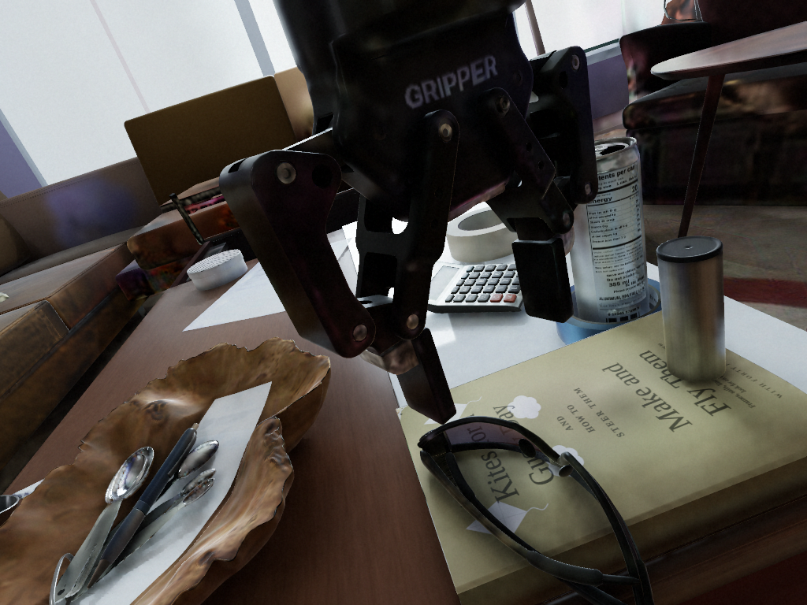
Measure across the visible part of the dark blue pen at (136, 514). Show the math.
Real size ≈ 13.8 cm
Edge pixels: (87, 588), (198, 424)
Size in pixels = √((198 - 87)² + (588 - 424)²) = 198 px
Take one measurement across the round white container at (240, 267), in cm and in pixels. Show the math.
Real size ≈ 10.3 cm
Edge pixels: (195, 287), (246, 266)
Size in pixels = √((246 - 195)² + (287 - 266)²) = 55 px
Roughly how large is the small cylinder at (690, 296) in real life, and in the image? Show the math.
Real size ≈ 8.6 cm
Edge pixels: (689, 236), (692, 381)
Size in pixels = √((692 - 689)² + (381 - 236)²) = 145 px
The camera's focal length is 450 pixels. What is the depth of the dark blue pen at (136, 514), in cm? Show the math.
Distance from the camera = focal length × real size / size in pixels = 450 × 13.8 / 198 = 31.4 cm
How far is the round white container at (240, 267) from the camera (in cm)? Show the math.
Distance from the camera = focal length × real size / size in pixels = 450 × 10.3 / 55 = 84.3 cm
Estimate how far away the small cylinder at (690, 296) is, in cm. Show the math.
Distance from the camera = focal length × real size / size in pixels = 450 × 8.6 / 145 = 26.7 cm
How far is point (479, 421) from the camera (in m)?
0.245
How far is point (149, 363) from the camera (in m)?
0.636
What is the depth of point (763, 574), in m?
0.211
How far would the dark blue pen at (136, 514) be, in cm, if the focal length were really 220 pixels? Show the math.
Distance from the camera = focal length × real size / size in pixels = 220 × 13.8 / 198 = 15.3 cm
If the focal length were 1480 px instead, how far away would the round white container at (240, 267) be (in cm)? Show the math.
Distance from the camera = focal length × real size / size in pixels = 1480 × 10.3 / 55 = 277.2 cm
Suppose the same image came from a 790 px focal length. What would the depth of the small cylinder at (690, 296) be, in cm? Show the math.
Distance from the camera = focal length × real size / size in pixels = 790 × 8.6 / 145 = 46.9 cm
